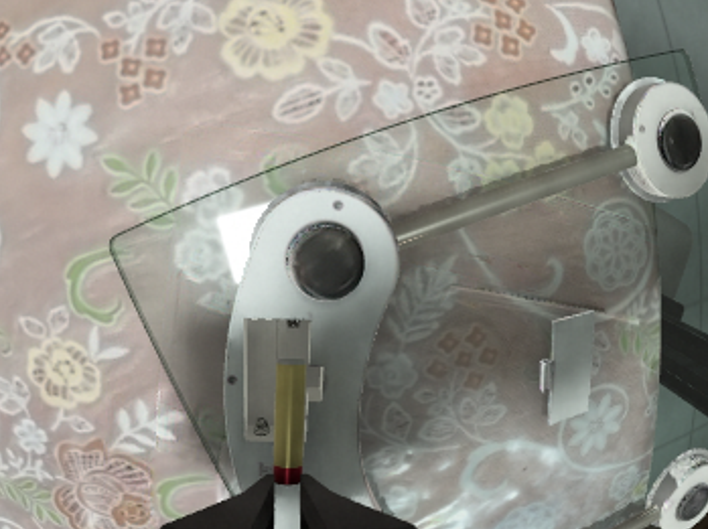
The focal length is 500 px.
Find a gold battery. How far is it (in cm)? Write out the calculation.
Pixel: (291, 388)
Edge pixels: (287, 486), (291, 358)
Span in pixels = √((291 − 287)² + (486 − 358)²) = 128 px
Actual span ≈ 4.3 cm
Depth = focal length × actual span ÷ span in pixels = 500 × 4.3 ÷ 128 = 16.8 cm
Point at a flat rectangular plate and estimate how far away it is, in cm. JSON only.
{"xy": [575, 347], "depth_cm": 18.5}
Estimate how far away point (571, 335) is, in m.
0.18
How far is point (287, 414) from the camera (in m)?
0.16
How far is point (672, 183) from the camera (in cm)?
15.3
